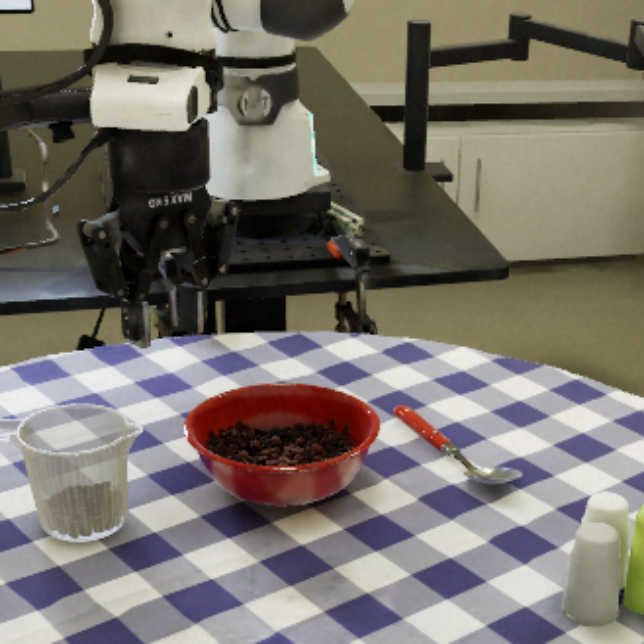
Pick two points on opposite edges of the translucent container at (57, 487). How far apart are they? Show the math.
Actual span ≈ 10.6 cm
Opposite edges: (57, 407), (57, 538)
Apparent span = 538 - 407 = 131 px
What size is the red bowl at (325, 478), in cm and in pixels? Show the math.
Actual span ≈ 14.5 cm
Opposite edges: (190, 445), (369, 445)
Apparent span = 369 - 190 = 179 px
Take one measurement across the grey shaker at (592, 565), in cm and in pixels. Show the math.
Actual span ≈ 7.8 cm
Opposite edges: (589, 626), (595, 522)
Apparent span = √((595 - 589)² + (626 - 522)²) = 104 px
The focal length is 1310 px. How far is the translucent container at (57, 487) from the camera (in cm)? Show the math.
Depth = focal length · actual span / apparent span = 1310 · 10.6 / 131 = 106.0 cm
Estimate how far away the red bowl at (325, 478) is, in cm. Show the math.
Depth = focal length · actual span / apparent span = 1310 · 14.5 / 179 = 106.1 cm
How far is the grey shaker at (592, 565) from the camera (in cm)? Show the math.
Depth = focal length · actual span / apparent span = 1310 · 7.8 / 104 = 98.2 cm
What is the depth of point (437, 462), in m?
1.178
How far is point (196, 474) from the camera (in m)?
1.134
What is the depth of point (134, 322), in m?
1.003
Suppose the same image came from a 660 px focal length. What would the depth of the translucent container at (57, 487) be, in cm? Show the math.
Depth = focal length · actual span / apparent span = 660 · 10.6 / 131 = 53.4 cm
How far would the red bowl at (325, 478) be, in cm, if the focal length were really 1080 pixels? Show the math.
Depth = focal length · actual span / apparent span = 1080 · 14.5 / 179 = 87.5 cm
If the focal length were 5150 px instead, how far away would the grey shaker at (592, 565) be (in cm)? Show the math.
Depth = focal length · actual span / apparent span = 5150 · 7.8 / 104 = 386.2 cm
